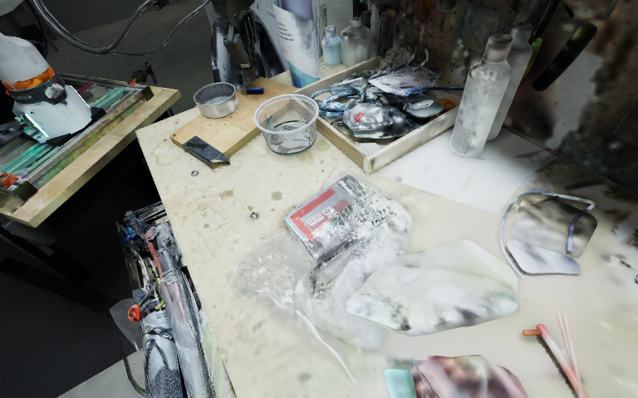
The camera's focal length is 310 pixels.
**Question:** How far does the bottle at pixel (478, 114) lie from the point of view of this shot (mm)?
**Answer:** Approx. 455mm

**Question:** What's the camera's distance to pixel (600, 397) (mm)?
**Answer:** Approx. 299mm

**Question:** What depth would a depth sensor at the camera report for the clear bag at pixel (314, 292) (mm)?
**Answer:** Approx. 376mm

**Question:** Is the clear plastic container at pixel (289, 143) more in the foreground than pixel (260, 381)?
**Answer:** No

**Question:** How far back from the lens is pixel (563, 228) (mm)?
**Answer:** Approx. 413mm

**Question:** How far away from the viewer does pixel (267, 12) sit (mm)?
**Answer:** Approx. 1181mm

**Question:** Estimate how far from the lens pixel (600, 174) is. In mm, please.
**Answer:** Approx. 484mm

